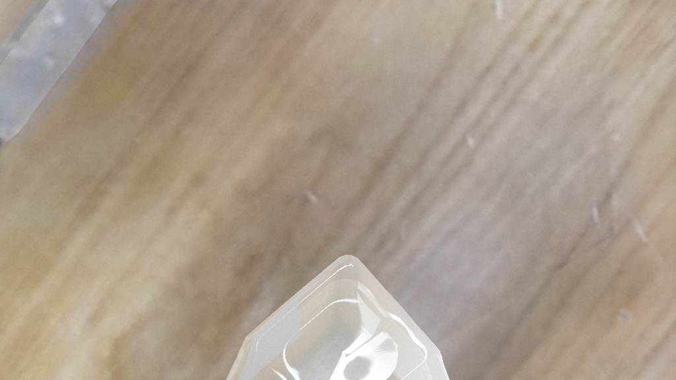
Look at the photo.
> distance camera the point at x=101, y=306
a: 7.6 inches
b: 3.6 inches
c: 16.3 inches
a
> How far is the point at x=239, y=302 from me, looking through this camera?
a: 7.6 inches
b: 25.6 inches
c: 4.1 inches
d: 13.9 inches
a
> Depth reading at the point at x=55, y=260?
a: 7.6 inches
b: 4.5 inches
a
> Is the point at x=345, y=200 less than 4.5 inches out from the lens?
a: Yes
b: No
b
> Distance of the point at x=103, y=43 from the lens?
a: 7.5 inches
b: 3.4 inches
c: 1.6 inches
a
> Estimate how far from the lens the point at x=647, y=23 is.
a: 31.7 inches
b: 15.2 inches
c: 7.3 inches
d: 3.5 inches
c
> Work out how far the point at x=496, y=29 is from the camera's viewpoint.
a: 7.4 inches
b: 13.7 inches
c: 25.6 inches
a
